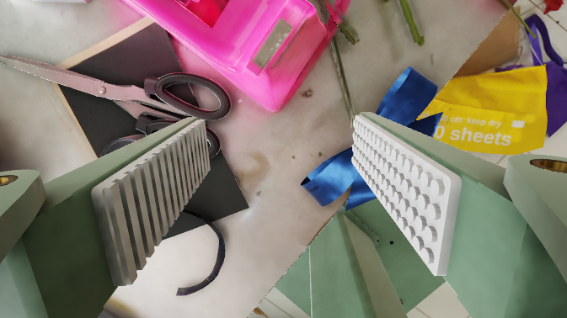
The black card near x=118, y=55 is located 197 millimetres from the end effector's fingertips.
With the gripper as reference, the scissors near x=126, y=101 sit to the left.
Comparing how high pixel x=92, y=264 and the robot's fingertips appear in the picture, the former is lower.
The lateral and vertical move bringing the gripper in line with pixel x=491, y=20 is 165 millimetres to the right and 65 millimetres up.
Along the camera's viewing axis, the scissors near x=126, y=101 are 242 millimetres out.
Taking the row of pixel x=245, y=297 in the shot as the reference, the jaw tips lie above it.
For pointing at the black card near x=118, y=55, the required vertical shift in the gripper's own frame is up.
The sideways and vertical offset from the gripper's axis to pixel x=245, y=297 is 35 millimetres to the left and 190 millimetres down.
